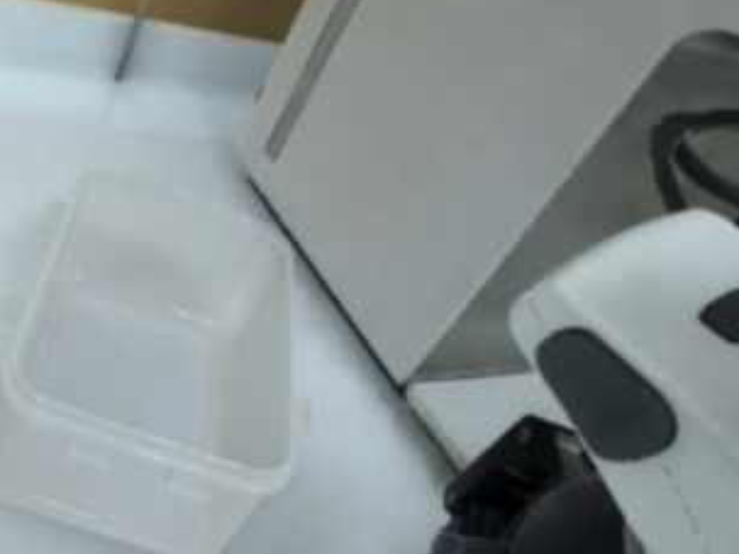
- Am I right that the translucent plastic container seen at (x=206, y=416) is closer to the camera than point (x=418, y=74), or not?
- yes
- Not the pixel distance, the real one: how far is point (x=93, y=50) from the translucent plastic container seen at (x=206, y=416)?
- approximately 36.8 cm
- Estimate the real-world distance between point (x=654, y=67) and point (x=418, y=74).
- approximately 13.4 cm
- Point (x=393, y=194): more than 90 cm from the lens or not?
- no
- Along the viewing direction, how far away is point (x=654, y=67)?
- approximately 38.6 cm
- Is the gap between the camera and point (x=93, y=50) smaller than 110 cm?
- yes
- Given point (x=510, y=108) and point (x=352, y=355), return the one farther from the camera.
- point (x=352, y=355)
